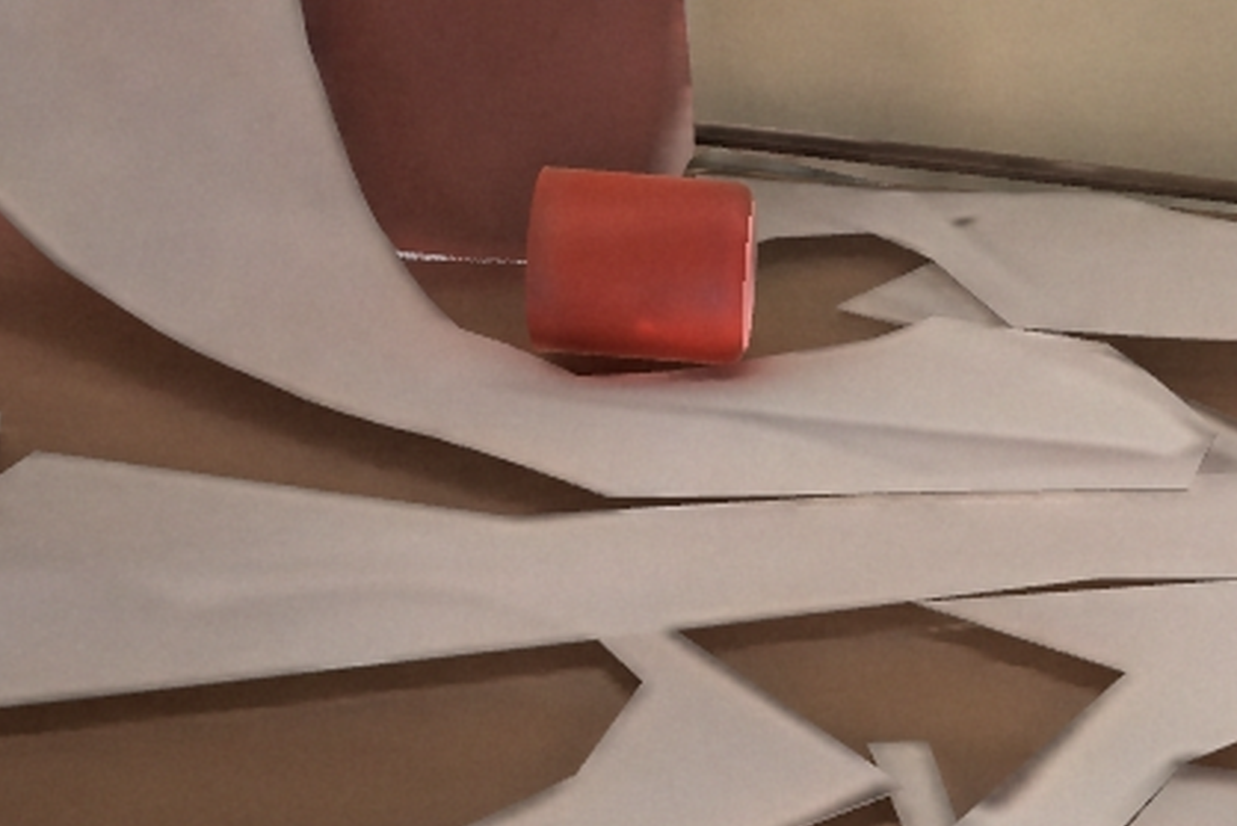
I'm curious how wide the red glue cap is.
About 2.3 cm.
What is the depth value of the red glue cap?
The red glue cap sits about 21.1 cm away.
